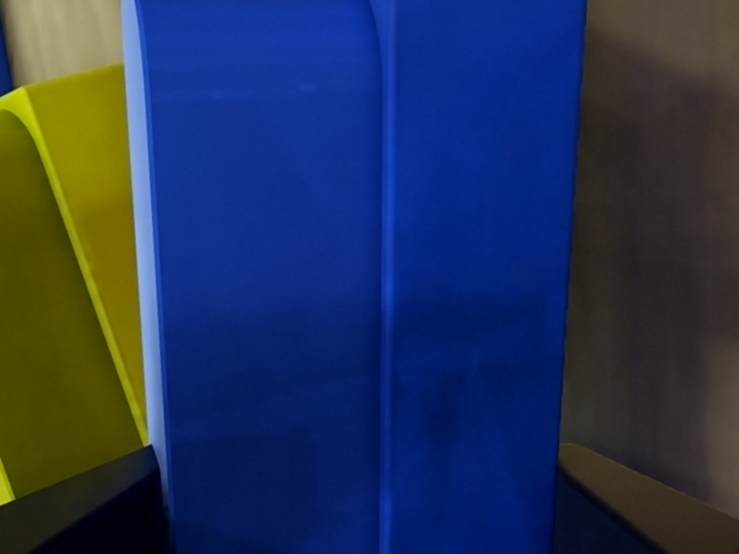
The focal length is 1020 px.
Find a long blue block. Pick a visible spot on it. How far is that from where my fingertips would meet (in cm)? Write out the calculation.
Where the fingertips would meet: pixel (374, 471), depth ≈ 11.9 cm
Long blue block: pixel (354, 118), depth ≈ 9.0 cm
Forward = object depth - fingertip depth = 9.0 - 11.9 = -2.9 cm
Right of the fingertips ≈ -0.1 cm
Down from the fingertips ≈ -4.0 cm
Straight-line distance = √(forward² + right² + down²) = √((-2.9)² + (-0.1)² + (-4.0)²) = 4.9 cm
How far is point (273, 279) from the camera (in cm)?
9.1
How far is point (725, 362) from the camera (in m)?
0.130
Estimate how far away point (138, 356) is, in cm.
16.0
